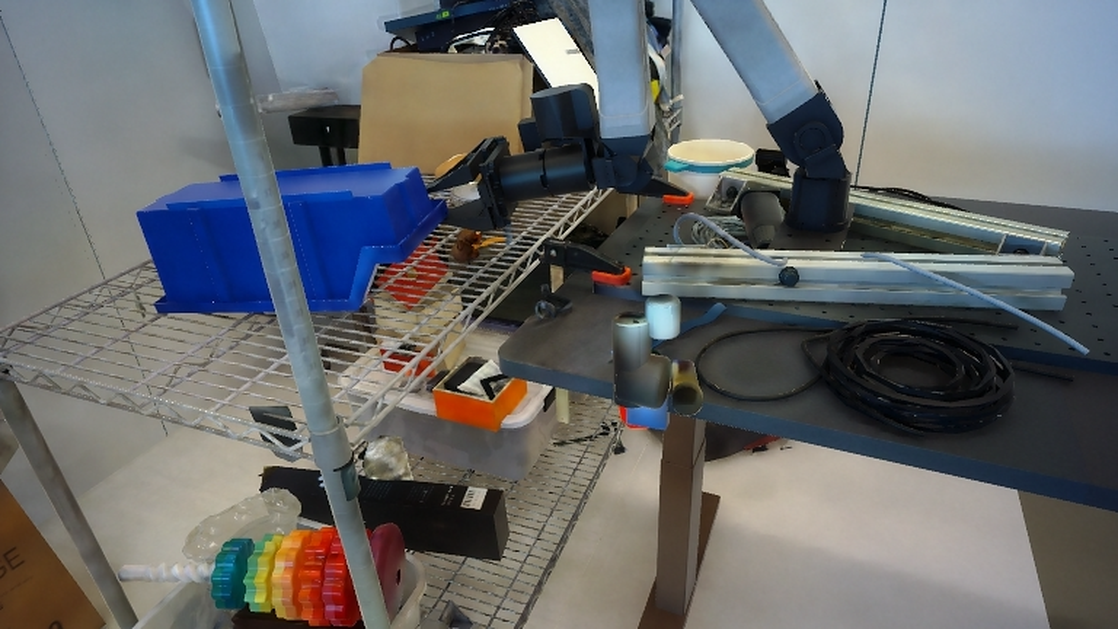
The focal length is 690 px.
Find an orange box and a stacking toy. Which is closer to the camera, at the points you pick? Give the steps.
Orange box: at (476, 385), depth ≈ 130.9 cm
Stacking toy: at (303, 561), depth ≈ 97.8 cm
Depths: 97.8 < 130.9
Closer: stacking toy
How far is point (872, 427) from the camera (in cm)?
53.9
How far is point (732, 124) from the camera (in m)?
1.739
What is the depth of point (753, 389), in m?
0.590
